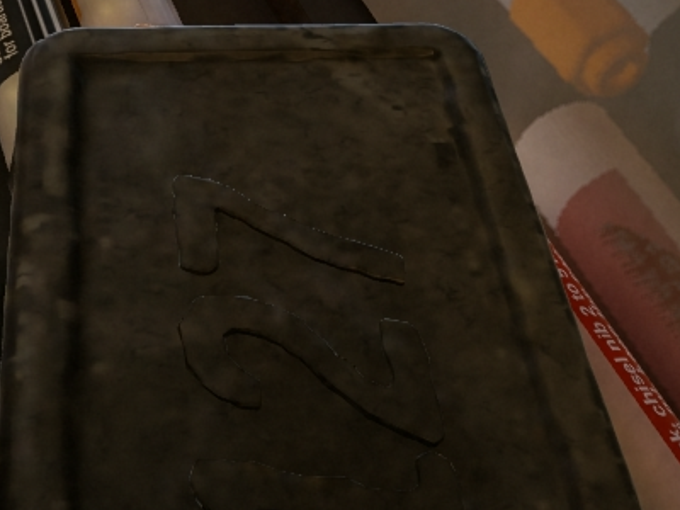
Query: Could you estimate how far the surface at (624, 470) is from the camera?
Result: 9 centimeters.
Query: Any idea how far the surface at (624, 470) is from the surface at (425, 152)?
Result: 4 centimeters.
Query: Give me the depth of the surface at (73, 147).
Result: 10 centimeters.
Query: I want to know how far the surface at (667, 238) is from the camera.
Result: 13 centimeters.
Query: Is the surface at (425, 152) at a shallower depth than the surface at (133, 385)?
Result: Nope.
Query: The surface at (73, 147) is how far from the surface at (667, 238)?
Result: 7 centimeters.
